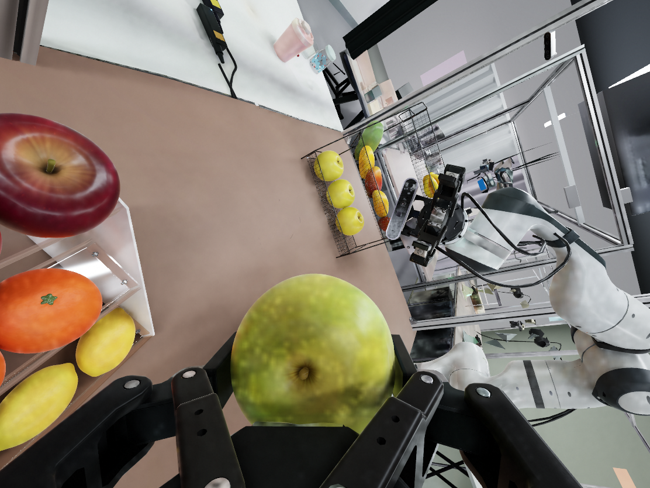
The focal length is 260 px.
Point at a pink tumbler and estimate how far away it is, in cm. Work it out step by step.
Pixel: (290, 43)
Edge pixels: (278, 56), (309, 25)
Span in pixels = √((309 - 278)² + (56 - 25)²) = 44 px
Real span ≈ 16.3 cm
Depth = focal length · real span / span in pixels = 260 · 16.3 / 44 = 96.3 cm
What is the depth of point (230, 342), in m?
0.134
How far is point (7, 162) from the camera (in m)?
0.160
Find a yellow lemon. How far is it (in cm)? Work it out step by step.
Pixel: (31, 404)
Edge pixels: (15, 387), (49, 425)
Span in pixels = √((49 - 15)² + (425 - 387)²) = 51 px
Real span ≈ 5.5 cm
Depth = focal length · real span / span in pixels = 260 · 5.5 / 51 = 28.0 cm
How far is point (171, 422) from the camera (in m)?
0.097
